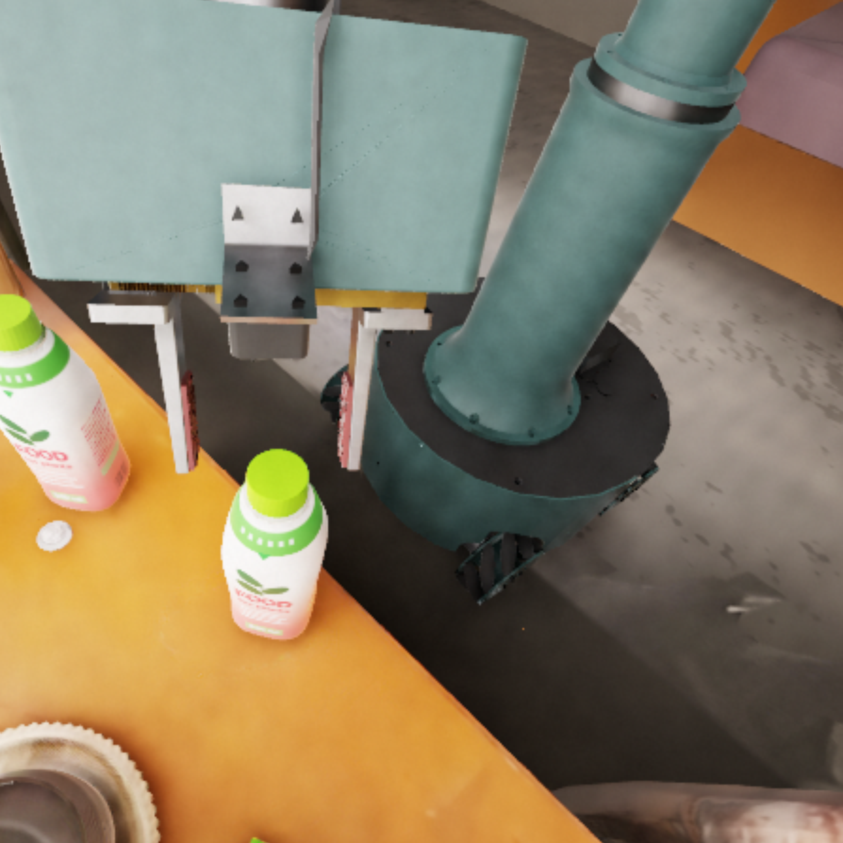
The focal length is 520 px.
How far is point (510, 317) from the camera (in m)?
0.647
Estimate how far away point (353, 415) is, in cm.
21.8
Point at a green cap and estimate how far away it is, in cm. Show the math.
Location: (264, 478)
Edge pixels: (277, 449), (277, 518)
Span in pixels = 518 - 449 = 69 px
Physical span ~ 3.4 cm
Depth = focal length * physical span / span in pixels = 520 * 3.4 / 69 = 25.6 cm
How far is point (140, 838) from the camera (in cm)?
30.1
